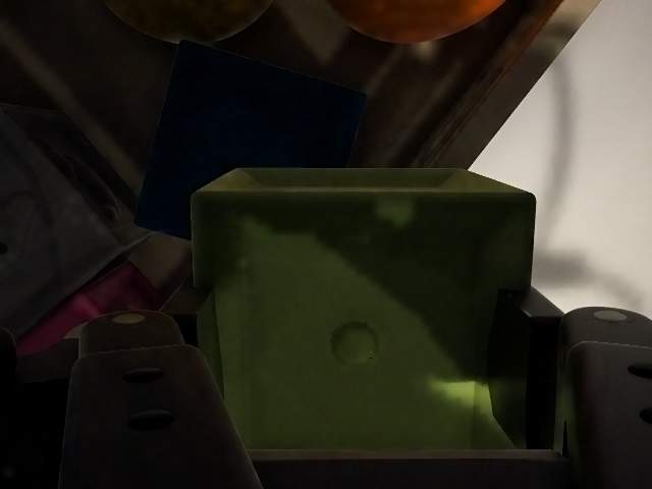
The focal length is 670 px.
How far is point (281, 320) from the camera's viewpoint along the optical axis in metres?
0.113

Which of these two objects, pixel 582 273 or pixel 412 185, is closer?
pixel 412 185

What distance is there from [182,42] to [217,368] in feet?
0.359

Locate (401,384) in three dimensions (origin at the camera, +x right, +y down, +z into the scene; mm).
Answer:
(13, 24, 115)

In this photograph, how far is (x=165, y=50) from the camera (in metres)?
0.236

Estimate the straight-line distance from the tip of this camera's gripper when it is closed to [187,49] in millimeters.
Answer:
96

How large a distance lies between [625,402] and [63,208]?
6.91 inches

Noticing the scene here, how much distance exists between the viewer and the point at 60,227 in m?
0.195

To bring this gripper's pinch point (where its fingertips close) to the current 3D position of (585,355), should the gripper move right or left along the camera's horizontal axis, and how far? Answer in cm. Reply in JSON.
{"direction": "right", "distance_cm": 1.7}

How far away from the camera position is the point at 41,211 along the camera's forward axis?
0.195m

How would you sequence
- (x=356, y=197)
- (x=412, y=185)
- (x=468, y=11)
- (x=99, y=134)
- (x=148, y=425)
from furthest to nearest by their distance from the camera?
1. (x=99, y=134)
2. (x=468, y=11)
3. (x=412, y=185)
4. (x=356, y=197)
5. (x=148, y=425)

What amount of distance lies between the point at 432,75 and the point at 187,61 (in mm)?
93

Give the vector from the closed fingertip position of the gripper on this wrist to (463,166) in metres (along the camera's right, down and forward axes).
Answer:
(0.034, -0.037, 0.064)

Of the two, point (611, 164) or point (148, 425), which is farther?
point (611, 164)

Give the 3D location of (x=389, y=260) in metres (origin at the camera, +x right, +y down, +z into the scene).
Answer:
(0.010, 0.003, 0.111)

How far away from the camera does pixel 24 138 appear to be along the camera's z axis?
0.188m

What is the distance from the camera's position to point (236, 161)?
0.631ft

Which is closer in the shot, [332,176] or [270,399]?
[270,399]

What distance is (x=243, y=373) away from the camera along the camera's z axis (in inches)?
4.52

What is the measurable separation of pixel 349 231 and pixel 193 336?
32 millimetres

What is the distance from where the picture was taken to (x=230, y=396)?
0.374ft

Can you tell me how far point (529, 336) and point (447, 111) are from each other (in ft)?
0.529

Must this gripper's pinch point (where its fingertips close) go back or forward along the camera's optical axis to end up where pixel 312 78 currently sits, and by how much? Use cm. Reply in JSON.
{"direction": "forward", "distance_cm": 5.5}

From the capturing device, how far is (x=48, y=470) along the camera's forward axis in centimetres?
7.8

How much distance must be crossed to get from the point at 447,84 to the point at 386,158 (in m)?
0.034

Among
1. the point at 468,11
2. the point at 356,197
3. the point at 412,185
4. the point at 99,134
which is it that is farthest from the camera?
the point at 99,134

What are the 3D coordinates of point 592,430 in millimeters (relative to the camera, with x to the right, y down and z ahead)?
(18, 13, 47)
